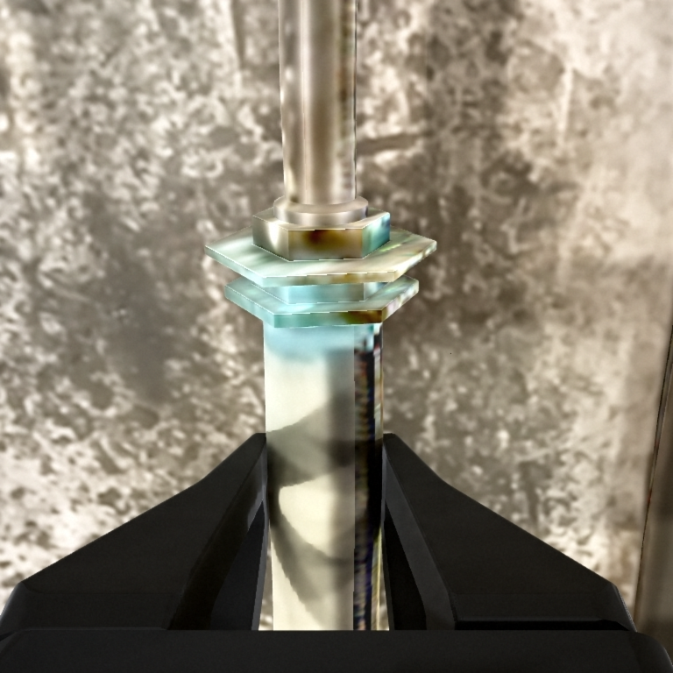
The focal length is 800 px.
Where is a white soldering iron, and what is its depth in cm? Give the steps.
Position in the image: (318, 494)
Endpoints: (271, 567), (357, 3)
Size in pixels = √((357 - 271)² + (567 - 3)²) = 571 px
True size ≈ 10.6 cm
Depth = focal length × true size / size in pixels = 800 × 10.6 / 571 = 14.9 cm
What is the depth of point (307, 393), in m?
0.14
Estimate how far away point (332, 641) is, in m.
0.08
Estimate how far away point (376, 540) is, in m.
0.16
